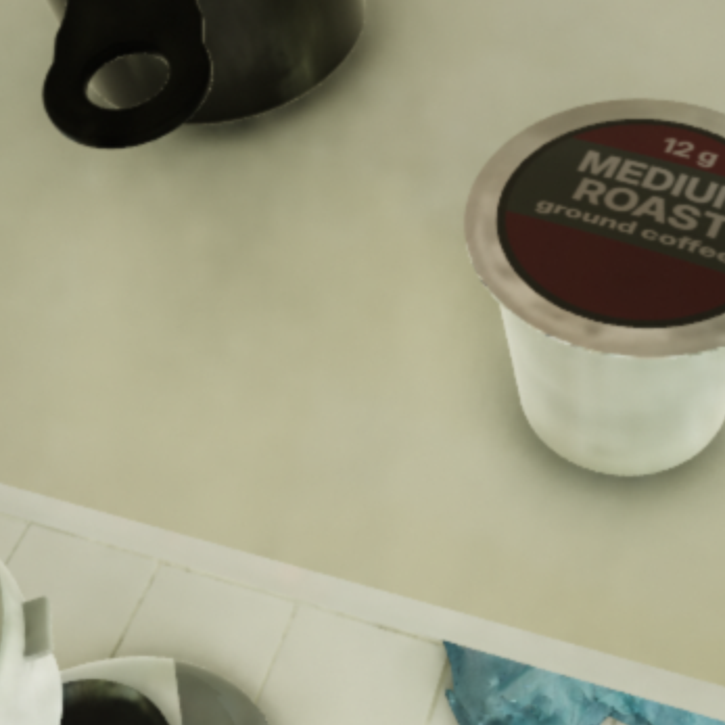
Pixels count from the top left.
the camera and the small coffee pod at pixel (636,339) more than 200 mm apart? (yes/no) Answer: No
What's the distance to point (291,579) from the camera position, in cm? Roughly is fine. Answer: I'd estimate 17 cm.
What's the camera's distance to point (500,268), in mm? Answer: About 136 mm.
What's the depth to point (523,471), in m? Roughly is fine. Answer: About 0.17 m from the camera.
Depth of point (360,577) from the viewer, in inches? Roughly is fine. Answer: I'd say 6 in.
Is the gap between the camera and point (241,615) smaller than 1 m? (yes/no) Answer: Yes
